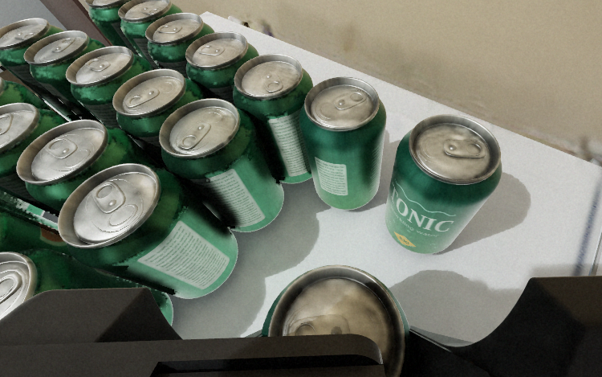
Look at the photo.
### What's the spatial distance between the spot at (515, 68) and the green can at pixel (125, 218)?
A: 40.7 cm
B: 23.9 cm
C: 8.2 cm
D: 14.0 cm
A: 40.7 cm

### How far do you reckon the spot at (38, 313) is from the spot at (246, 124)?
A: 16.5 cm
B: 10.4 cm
A: 16.5 cm

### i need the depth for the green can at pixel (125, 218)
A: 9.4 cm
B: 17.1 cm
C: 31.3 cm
B: 17.1 cm

